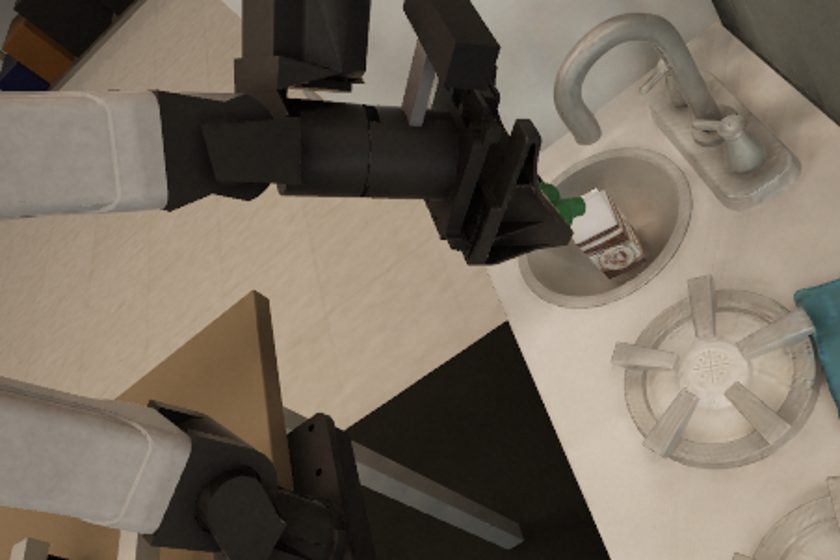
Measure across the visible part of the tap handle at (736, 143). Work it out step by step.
Physical span ≈ 4.9 cm
Edges: (715, 121), (759, 167)
Span in pixels = sqrt((759 - 715)^2 + (167 - 121)^2) = 64 px
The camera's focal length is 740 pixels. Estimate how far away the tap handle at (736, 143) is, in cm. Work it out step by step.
Depth = focal length * physical span / span in pixels = 740 * 4.9 / 64 = 56.7 cm
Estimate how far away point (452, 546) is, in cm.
114.9
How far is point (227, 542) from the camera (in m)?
0.411
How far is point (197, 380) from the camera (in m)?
0.635
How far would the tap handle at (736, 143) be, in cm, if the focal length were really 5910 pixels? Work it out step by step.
Depth = focal length * physical span / span in pixels = 5910 * 4.9 / 64 = 452.5 cm
